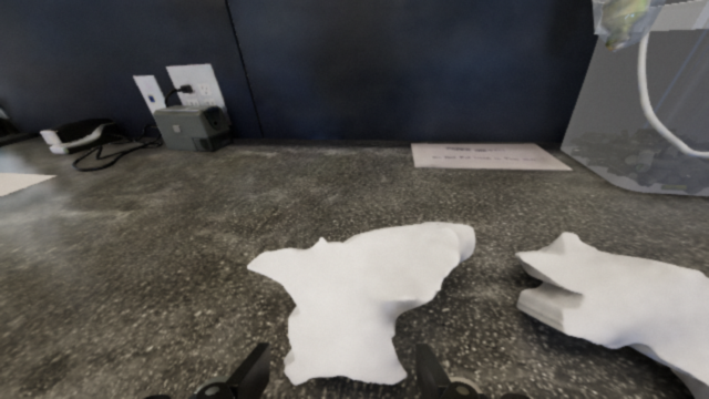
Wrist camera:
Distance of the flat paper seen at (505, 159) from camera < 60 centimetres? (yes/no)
Yes
